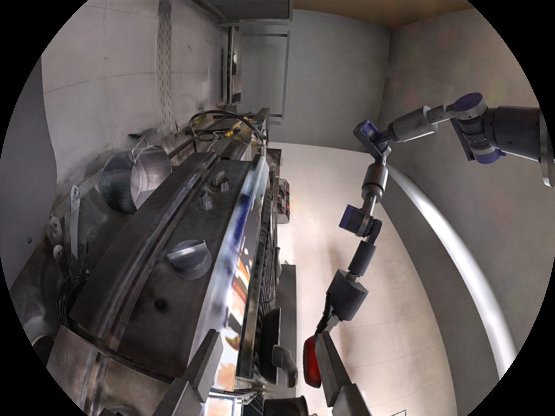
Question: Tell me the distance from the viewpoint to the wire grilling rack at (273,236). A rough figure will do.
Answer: 56 centimeters

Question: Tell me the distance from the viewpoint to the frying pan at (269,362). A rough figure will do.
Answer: 27 centimeters

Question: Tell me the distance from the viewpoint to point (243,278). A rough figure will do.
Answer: 29 centimeters

